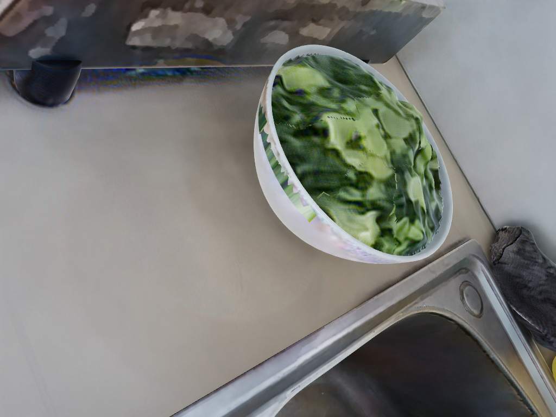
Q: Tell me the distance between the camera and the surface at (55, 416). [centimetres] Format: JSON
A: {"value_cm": 17.6}
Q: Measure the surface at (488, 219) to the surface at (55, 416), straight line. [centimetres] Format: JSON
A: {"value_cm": 45.5}
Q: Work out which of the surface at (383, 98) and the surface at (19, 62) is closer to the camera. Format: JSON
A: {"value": "surface at (19, 62)"}
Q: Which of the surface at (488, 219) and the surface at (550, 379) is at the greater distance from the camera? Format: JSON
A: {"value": "surface at (488, 219)"}
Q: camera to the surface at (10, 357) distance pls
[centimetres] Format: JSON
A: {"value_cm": 17.6}
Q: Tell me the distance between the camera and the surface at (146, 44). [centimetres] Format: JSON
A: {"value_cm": 22.8}
